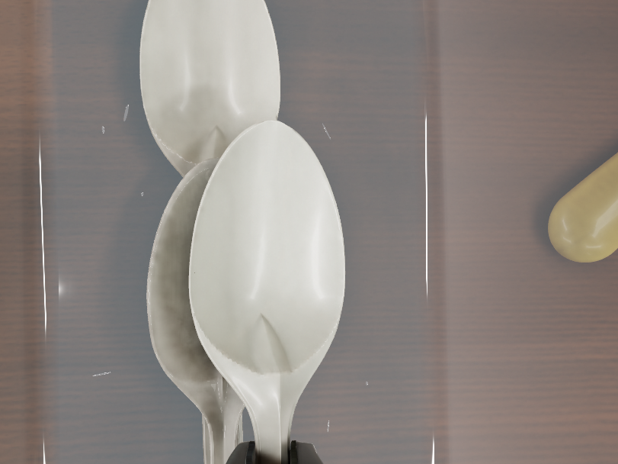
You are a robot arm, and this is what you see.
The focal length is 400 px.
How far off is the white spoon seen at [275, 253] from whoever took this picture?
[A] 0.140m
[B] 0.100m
B
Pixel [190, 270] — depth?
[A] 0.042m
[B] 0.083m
B
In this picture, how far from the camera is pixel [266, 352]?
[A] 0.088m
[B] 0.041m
A
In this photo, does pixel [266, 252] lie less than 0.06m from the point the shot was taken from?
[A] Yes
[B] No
B
